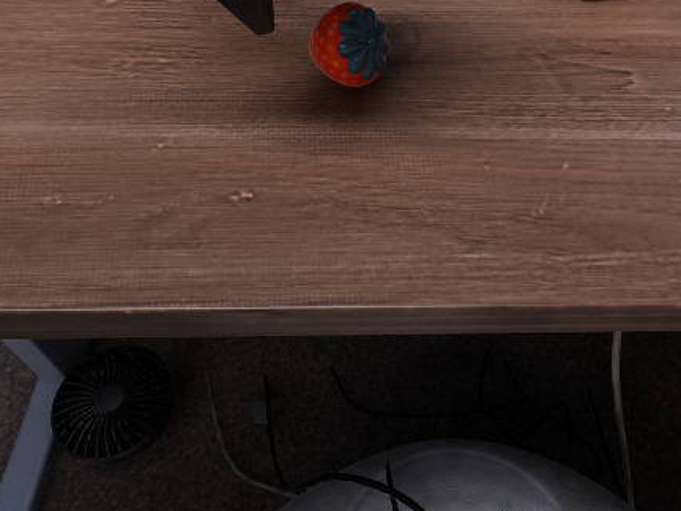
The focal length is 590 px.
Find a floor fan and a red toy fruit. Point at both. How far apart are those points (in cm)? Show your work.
Floor fan: pixel (101, 431), depth ≈ 105.5 cm
Red toy fruit: pixel (363, 49), depth ≈ 33.1 cm
Offset in the image plane ≈ 72.7 cm
Depth offset = 105.5 - 33.1 = 72.4 cm
Straight-line distance = √(offset in the image plane² + depth offset²) = √(72.7² + 72.4²) = 102.6 cm
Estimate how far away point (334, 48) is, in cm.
32.3
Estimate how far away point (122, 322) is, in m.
0.258
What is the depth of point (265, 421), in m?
1.127
